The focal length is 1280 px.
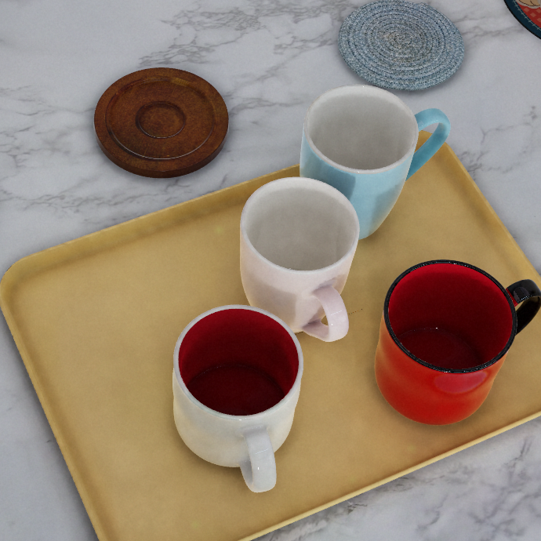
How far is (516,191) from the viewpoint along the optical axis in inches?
40.82

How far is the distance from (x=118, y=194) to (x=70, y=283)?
0.306 feet

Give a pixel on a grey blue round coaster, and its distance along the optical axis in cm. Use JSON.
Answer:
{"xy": [422, 45], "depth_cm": 111.0}

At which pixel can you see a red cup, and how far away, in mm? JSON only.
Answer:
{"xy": [450, 353], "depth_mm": 933}

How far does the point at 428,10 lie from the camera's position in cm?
113.4

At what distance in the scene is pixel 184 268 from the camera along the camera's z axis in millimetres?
968

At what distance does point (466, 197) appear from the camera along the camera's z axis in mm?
1023

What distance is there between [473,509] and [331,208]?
23.0 centimetres

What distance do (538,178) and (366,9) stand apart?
0.221m

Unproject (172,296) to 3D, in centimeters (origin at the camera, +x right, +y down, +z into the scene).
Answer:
(-7.3, 2.0, 95.4)

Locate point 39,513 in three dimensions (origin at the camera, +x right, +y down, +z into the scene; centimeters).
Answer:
(-15.4, 16.3, 85.8)

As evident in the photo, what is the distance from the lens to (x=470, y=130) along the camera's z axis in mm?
1070

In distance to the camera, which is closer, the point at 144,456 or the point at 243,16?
the point at 144,456

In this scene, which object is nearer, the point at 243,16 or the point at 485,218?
the point at 485,218

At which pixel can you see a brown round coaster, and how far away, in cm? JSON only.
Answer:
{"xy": [154, 113], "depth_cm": 104.9}

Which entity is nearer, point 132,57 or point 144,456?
point 144,456

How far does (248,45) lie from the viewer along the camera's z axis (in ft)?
3.631

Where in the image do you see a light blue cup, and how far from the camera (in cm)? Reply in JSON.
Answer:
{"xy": [376, 123], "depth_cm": 96.9}

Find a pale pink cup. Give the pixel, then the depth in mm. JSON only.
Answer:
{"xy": [281, 227], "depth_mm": 934}

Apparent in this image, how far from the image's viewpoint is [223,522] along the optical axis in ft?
2.816

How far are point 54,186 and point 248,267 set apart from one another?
21.1 centimetres

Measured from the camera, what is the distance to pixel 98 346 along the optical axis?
3.040 feet
